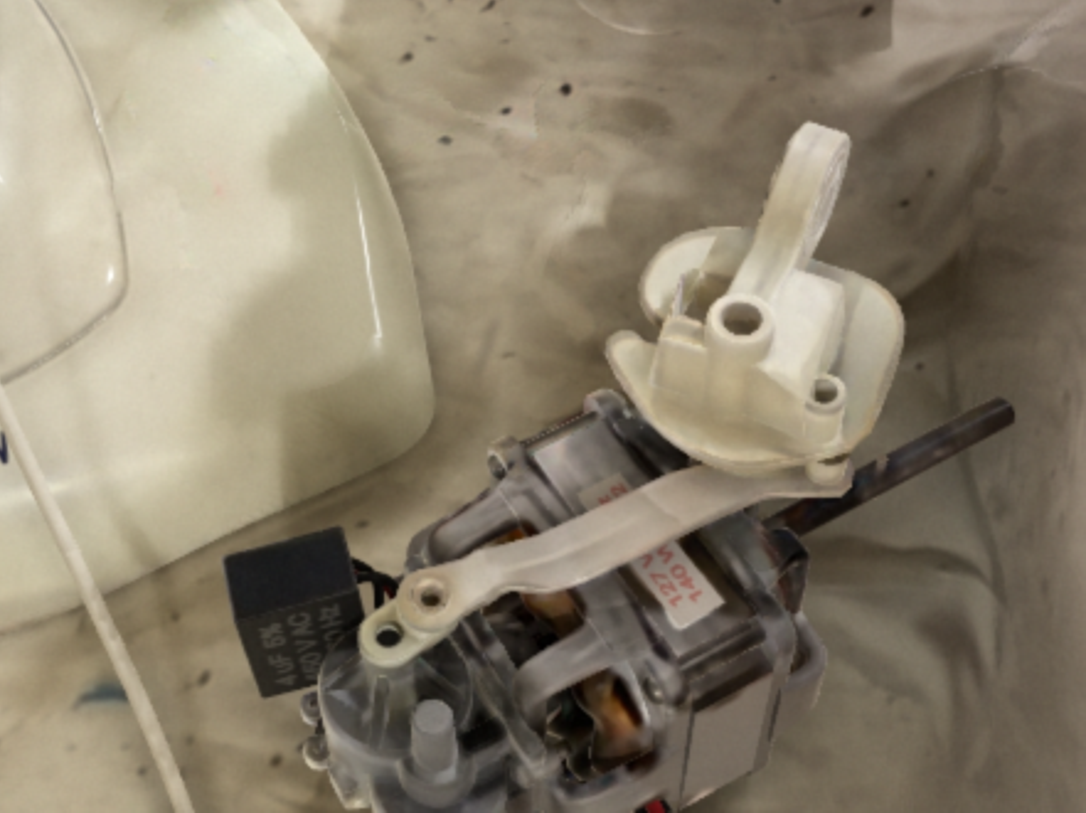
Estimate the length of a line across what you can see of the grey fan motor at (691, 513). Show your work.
Actual size ≈ 16.2 cm
Endpoints: (331, 783), (898, 360)
Size in pixels = √((898 − 331)² + (783 − 360)²) = 707 px
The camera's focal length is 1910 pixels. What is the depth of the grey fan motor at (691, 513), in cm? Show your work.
Depth = focal length × actual size / size in pixels = 1910 × 16.2 / 707 = 43.8 cm
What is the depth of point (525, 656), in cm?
45.0
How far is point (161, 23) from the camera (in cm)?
60.5
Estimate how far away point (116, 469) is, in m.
0.53
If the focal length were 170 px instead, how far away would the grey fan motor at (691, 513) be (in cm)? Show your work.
Depth = focal length × actual size / size in pixels = 170 × 16.2 / 707 = 3.9 cm
